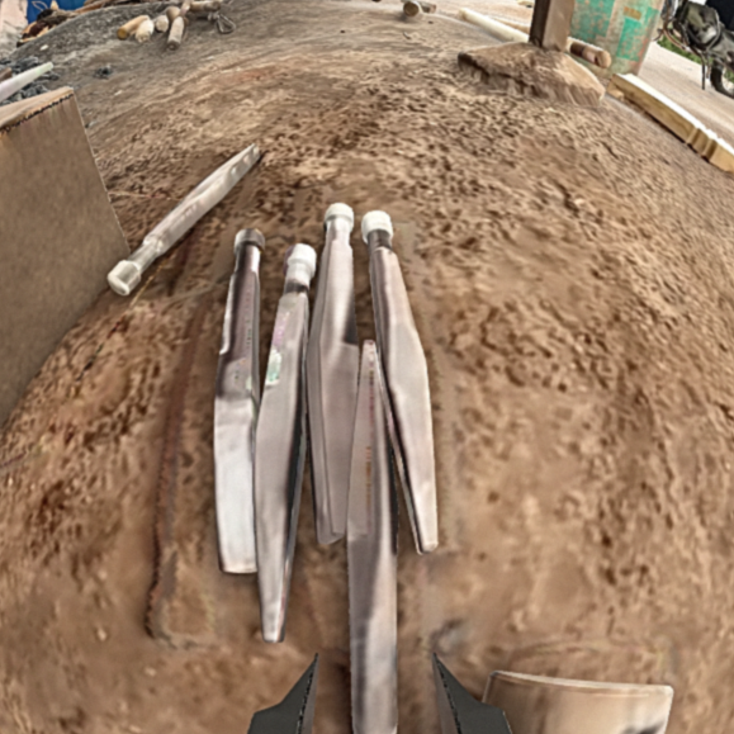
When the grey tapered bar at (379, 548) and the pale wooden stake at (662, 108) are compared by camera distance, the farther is the pale wooden stake.
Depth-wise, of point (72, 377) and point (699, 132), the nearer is point (72, 377).
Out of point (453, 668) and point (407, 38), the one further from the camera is point (407, 38).
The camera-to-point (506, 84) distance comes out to 42.1 cm.
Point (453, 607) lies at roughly 14.2 cm from the camera.
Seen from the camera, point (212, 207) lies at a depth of 30.4 cm.
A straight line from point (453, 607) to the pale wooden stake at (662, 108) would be 80.0 cm long.
